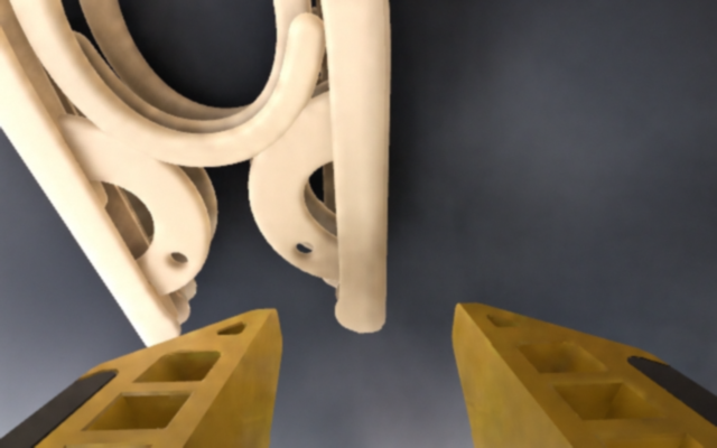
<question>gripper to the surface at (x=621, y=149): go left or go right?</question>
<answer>To bring the tool in line with the surface at (x=621, y=149), nudge it right.</answer>
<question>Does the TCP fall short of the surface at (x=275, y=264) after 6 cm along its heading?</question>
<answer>no</answer>
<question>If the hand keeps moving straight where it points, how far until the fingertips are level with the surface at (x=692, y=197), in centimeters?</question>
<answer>In the pointing direction, the distance still to close between the jaws and the surface at (x=692, y=197) is 3.1 cm.</answer>
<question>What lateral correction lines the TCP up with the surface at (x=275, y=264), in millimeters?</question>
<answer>Compared with the fingertips, the surface at (x=275, y=264) sits off to the side by 28 mm left.</answer>
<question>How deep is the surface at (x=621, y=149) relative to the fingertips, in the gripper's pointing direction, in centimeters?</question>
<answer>Only counting the approach direction, the surface at (x=621, y=149) is forward of the fingertip plane by 3.1 cm.</answer>
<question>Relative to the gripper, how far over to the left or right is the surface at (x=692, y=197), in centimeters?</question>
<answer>The left/right gap between the gripper fingers and the surface at (x=692, y=197) measures 9.8 cm right.</answer>
